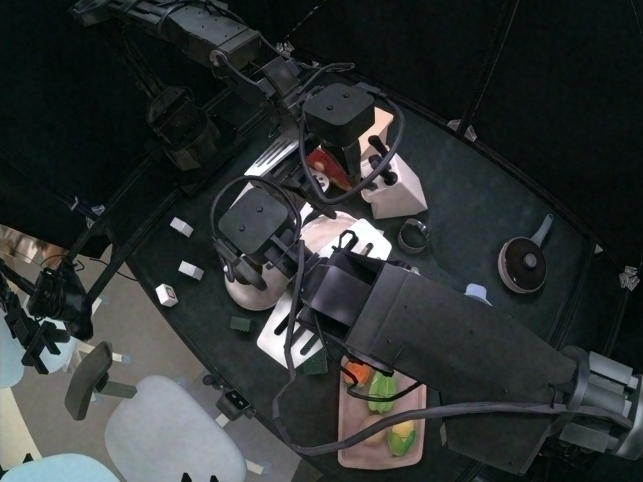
[request] The spot at (281, 113) and the cookie cutter @ (422, 227): which is further from the camera? Answer in a sentence.
[reply] Between the spot at (281, 113) and the cookie cutter @ (422, 227), the object deeper in the scene is the cookie cutter @ (422, 227).
[request] i need the depth for the white block @ (167, 299)
Round it. Answer in a sentence.
[reply] In this image, the depth of the white block @ (167, 299) is roughly 0.51 m.
[request] Say the depth of the dark green block @ (316, 365). Round it. Answer in a sentence.
[reply] Looking through the camera, the dark green block @ (316, 365) is about 0.44 m away.
[request] Is the spot at (504, 149) nearer the camera than the frying pan lid @ (524, 274), or is it the reverse? Answer in a sentence.
[reply] Between the spot at (504, 149) and the frying pan lid @ (524, 274), the one that comes first in depth is the frying pan lid @ (524, 274).
[request] I'm trying to figure out if the spot at (344, 196) or the spot at (611, 132) is closer to the camera. Which? Answer in a sentence.
[reply] When the spot at (344, 196) and the spot at (611, 132) are compared by distance to the camera, the closer is the spot at (344, 196).
[request] From where this photo was taken, how far away is the spot at (558, 46)? Round it. Answer in a sentence.
[reply] From the viewpoint of this photo, the spot at (558, 46) is 0.29 m away.
[request] What's the 3D distance the cookie cutter @ (422, 227) to the dark green block @ (316, 365)? Round it. Answer in a sentence.
[reply] Between the cookie cutter @ (422, 227) and the dark green block @ (316, 365), the distance is 0.29 m.
